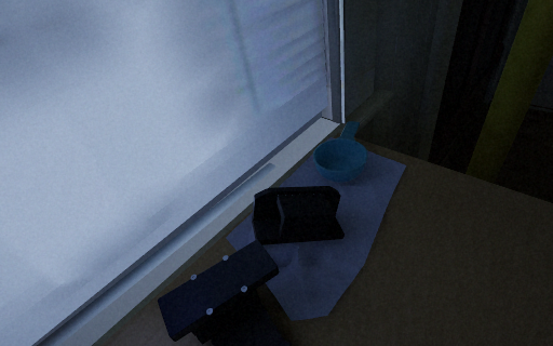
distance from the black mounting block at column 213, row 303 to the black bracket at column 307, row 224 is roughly 12 cm
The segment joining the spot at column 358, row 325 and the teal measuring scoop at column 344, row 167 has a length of 22 cm.
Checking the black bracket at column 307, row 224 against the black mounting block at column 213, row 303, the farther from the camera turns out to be the black bracket.
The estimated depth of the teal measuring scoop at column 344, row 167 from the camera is 44 cm.
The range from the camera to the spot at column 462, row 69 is 116 cm.
